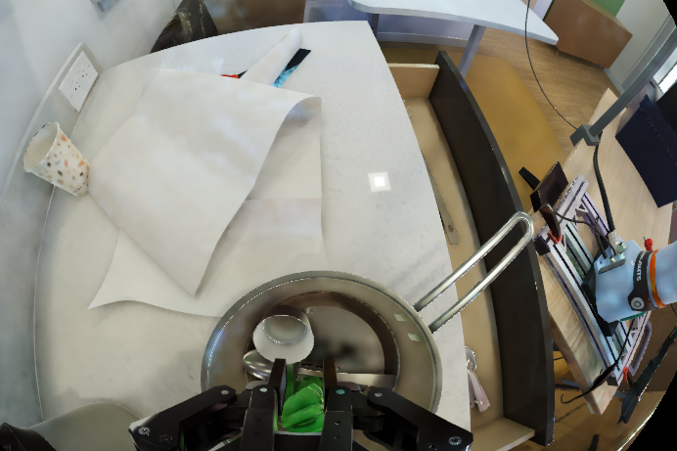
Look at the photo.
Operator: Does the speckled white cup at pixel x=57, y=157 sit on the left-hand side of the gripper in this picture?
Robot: yes
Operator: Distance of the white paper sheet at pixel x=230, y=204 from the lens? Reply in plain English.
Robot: The white paper sheet at pixel x=230, y=204 lies at roughly 10.7 in from the camera.
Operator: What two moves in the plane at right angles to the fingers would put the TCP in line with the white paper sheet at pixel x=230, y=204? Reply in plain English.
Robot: For a straight-on approach to the white paper sheet at pixel x=230, y=204, shift the end effector 3.2 in to the left and 4.6 in up.
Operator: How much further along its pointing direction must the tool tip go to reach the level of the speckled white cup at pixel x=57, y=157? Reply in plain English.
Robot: Along the gripper's pointing direction, the speckled white cup at pixel x=57, y=157 lies ahead of the fingertips by 3.5 in.
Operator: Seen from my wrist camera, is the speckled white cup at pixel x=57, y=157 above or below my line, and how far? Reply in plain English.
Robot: The TCP, moving up or down in the tool frame to center on the speckled white cup at pixel x=57, y=157, needs to go 7.1 in up.
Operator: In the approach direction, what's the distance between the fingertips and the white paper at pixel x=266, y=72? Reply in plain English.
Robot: To be level with the white paper at pixel x=266, y=72, the gripper must still advance 8.1 in.
